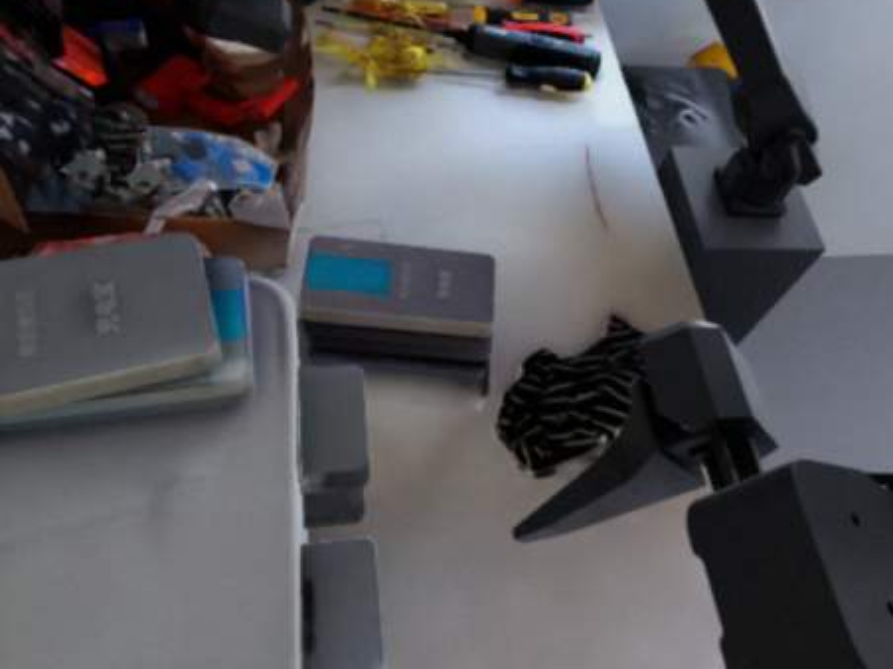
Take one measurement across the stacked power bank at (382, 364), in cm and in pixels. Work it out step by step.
Actual size ≈ 14.0 cm
Edges: (308, 356), (483, 376)
Size in the image = sqrt((483 - 308)^2 + (376 - 356)^2) = 176 px
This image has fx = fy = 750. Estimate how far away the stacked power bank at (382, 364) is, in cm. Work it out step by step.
Distance = focal length * actual size / size in the image = 750 * 14.0 / 176 = 59.7 cm
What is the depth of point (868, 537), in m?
0.177
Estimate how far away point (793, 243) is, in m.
0.780
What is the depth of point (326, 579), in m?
0.357
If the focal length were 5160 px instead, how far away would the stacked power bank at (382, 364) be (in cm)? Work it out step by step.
Distance = focal length * actual size / size in the image = 5160 * 14.0 / 176 = 410.5 cm
